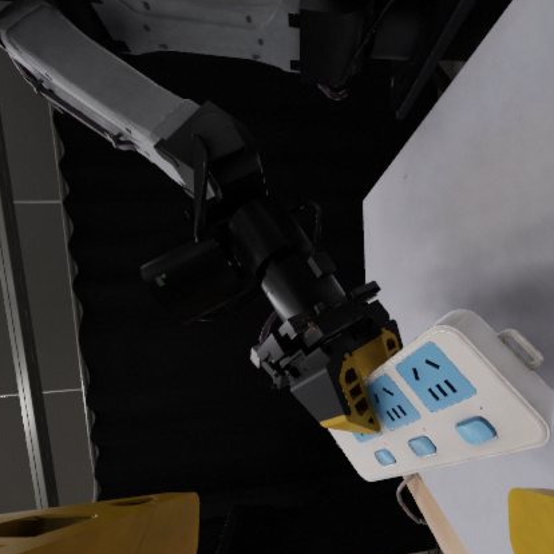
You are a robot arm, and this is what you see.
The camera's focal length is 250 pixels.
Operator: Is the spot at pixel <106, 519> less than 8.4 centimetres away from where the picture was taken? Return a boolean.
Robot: true
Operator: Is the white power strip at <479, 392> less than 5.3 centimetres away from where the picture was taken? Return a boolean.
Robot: false
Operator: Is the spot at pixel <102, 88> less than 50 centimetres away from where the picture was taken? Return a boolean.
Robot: true
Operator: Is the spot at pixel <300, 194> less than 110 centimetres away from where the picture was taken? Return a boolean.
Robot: false
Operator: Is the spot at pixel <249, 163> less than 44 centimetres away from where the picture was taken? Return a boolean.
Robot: true
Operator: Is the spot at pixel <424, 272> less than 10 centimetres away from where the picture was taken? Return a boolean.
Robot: false
